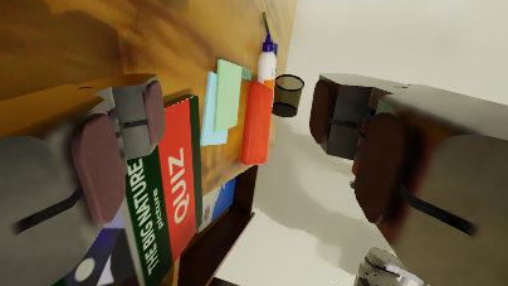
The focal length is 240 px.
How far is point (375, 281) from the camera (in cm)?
70.9
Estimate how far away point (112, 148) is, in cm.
7.3
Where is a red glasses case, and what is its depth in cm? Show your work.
Location: (259, 146)
Endpoints: (252, 165), (260, 83)
Size in the image = sqrt((260 - 252)^2 + (165 - 83)^2) = 82 px
Actual size ≈ 16.3 cm
Depth = focal length * actual size / size in the image = 240 * 16.3 / 82 = 47.7 cm
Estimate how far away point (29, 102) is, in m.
0.067
